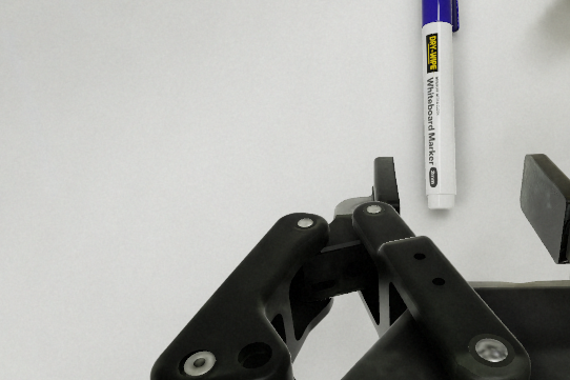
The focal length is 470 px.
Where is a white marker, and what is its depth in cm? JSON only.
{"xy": [433, 91], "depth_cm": 23.1}
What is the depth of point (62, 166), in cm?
24.6
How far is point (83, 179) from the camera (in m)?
0.245
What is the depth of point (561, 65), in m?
0.247
